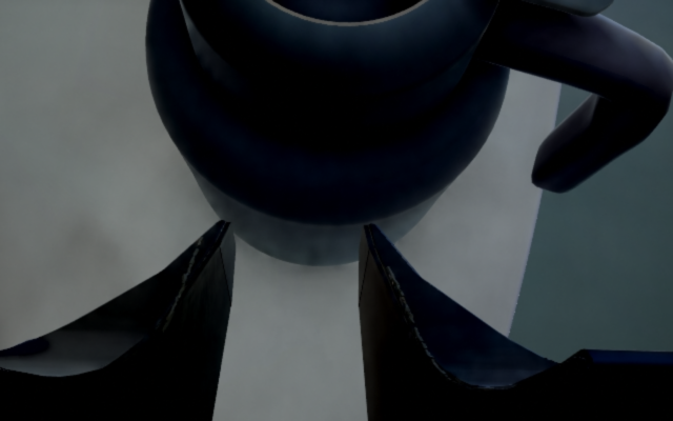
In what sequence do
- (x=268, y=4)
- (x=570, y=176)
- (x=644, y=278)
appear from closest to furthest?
(x=268, y=4), (x=570, y=176), (x=644, y=278)

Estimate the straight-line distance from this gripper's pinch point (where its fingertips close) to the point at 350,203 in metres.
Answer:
0.083

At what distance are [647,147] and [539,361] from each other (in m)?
1.256

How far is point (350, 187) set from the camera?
0.730ft

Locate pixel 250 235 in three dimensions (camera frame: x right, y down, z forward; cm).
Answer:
(-4.0, 1.2, 31.4)

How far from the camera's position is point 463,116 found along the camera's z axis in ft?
0.742

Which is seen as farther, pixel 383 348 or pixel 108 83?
pixel 108 83

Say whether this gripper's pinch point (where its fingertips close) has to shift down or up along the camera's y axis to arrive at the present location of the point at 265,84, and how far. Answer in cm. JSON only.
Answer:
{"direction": "up", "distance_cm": 3.5}

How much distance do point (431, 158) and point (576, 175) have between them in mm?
78

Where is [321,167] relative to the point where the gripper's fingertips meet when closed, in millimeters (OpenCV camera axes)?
(4, -15, 73)

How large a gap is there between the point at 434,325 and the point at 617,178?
1204mm

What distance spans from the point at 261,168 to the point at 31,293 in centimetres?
21.3

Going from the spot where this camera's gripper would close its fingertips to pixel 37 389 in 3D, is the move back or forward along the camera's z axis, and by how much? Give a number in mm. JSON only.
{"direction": "back", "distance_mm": 94}

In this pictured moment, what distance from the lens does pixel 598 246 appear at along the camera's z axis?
116.3 centimetres

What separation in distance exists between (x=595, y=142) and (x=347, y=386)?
0.196m

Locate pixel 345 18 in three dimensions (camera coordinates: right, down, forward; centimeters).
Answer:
(0.2, -5.3, 18.7)

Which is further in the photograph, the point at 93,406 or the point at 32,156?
the point at 32,156

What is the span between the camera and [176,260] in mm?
117

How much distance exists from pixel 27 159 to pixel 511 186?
0.280 meters

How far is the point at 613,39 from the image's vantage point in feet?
0.655

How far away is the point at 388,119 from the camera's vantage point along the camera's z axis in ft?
0.664

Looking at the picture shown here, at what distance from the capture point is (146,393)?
0.085 metres

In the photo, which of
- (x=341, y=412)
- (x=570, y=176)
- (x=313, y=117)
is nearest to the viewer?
(x=313, y=117)

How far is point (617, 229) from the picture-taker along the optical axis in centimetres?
117.2

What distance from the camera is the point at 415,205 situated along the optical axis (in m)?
0.248

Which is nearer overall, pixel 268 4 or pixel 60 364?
pixel 60 364

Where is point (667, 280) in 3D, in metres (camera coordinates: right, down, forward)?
(0.569, 0.120, 1.158)
